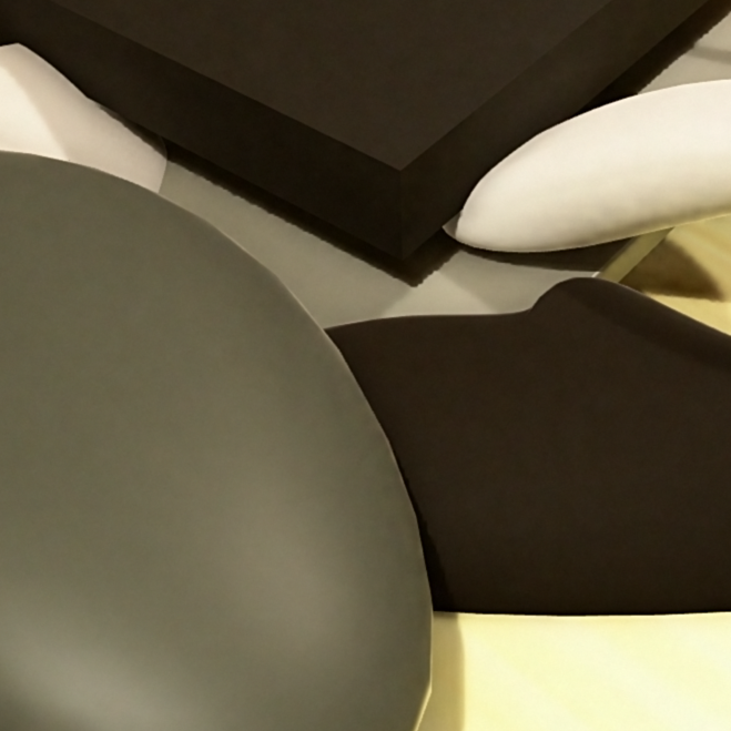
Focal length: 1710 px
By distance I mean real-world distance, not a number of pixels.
Operator: Say how far pixel (x=410, y=649) is from pixel (x=454, y=64). No need to be exact.
Robot: About 16 cm
Operator: Which is closest to the camera between pixel (x=568, y=379) and pixel (x=410, y=649)?
Robot: Pixel (x=410, y=649)
Operator: Which one's further back, pixel (x=439, y=580) or pixel (x=109, y=570)?
Robot: Pixel (x=439, y=580)
Operator: the depth at pixel (x=454, y=64)? No need to be exact.
Robot: About 41 cm
Operator: Please give distance of pixel (x=312, y=648) from pixel (x=568, y=379). No need to be exact.
Robot: About 10 cm
Operator: what is distance of pixel (x=595, y=721) to the camera
No need to be exact.
Robot: About 34 cm
Operator: Estimate the camera's range to pixel (x=312, y=648). No need to be exact.
Robot: About 30 cm
